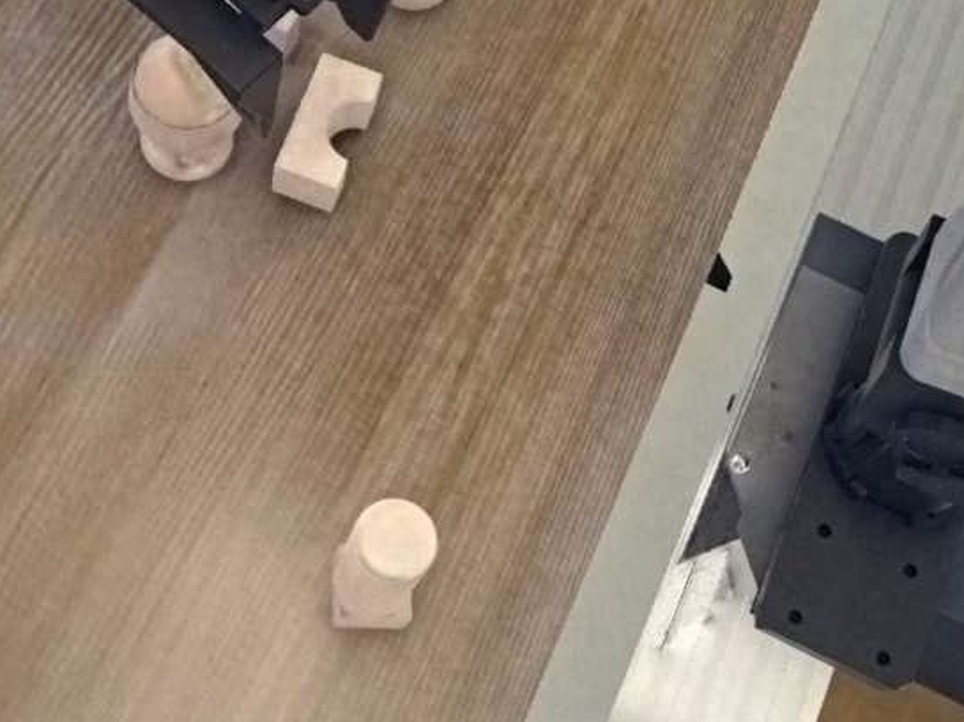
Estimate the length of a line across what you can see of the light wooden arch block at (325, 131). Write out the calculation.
True size ≈ 6.7 cm
Endpoints: (298, 199), (353, 63)
Size in the image = √((353 − 298)² + (199 − 63)²) = 147 px
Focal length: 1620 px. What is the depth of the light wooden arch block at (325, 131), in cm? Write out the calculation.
Depth = focal length × true size / size in the image = 1620 × 6.7 / 147 = 73.8 cm
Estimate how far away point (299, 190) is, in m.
0.73
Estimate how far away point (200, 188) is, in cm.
73.6
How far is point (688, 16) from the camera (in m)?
0.81
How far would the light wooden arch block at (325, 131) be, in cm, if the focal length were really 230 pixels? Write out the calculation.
Depth = focal length × true size / size in the image = 230 × 6.7 / 147 = 10.5 cm
